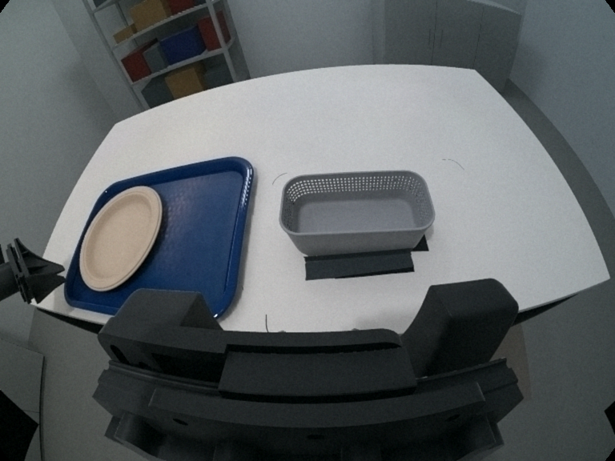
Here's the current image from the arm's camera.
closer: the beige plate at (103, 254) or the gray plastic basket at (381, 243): the gray plastic basket
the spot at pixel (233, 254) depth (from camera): 34 cm
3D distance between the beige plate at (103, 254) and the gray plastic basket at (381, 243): 49 cm
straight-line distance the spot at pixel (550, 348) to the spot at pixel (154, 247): 151 cm
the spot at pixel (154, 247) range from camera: 39 cm
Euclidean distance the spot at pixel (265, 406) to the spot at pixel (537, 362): 136 cm
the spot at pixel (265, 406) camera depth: 3 cm
